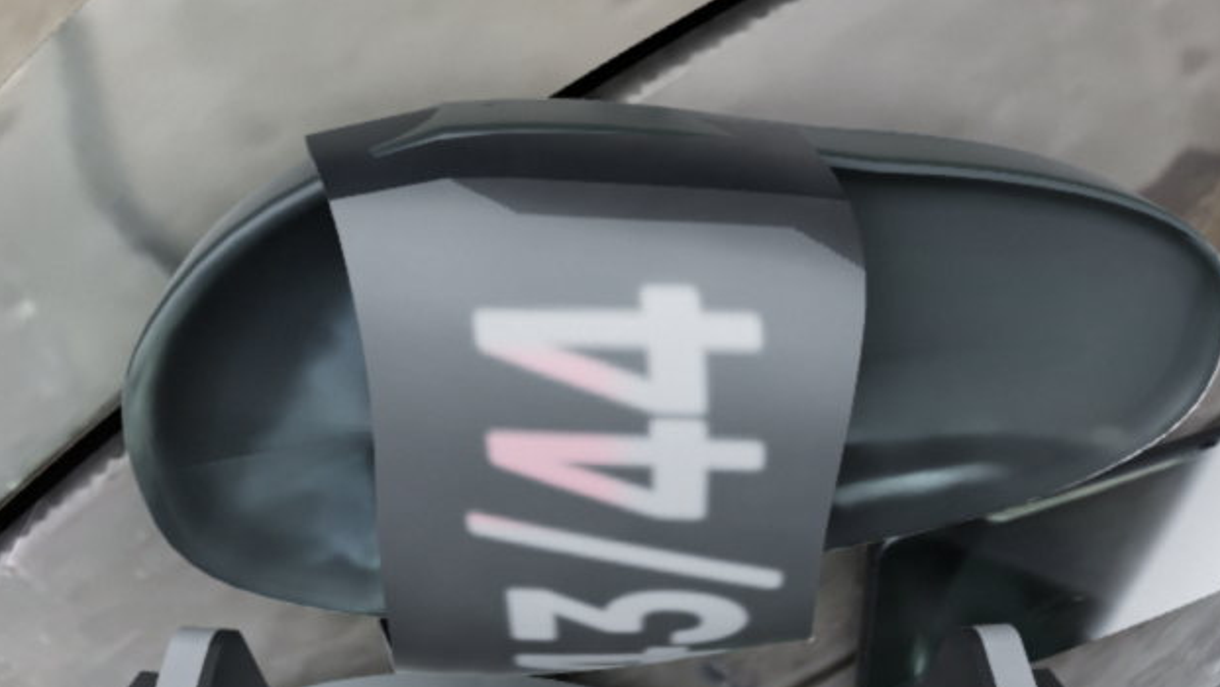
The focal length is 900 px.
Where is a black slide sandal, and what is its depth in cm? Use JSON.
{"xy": [510, 460], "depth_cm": 11.8}
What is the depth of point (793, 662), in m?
0.238
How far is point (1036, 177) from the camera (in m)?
0.138
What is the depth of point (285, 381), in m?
0.140
